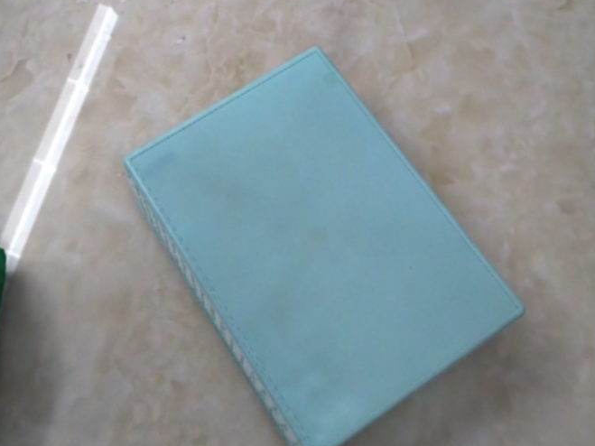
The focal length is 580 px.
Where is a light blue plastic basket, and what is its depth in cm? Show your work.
Pixel: (350, 268)
Endpoints: (213, 105), (417, 391)
Size in pixels = √((417 − 213)² + (391 − 105)²) = 351 px
Real size ≈ 26.9 cm
Depth = focal length × real size ÷ size in pixels = 580 × 26.9 ÷ 351 = 44.5 cm
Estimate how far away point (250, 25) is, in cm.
59.7
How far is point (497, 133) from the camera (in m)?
0.559
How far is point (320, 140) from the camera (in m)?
0.466
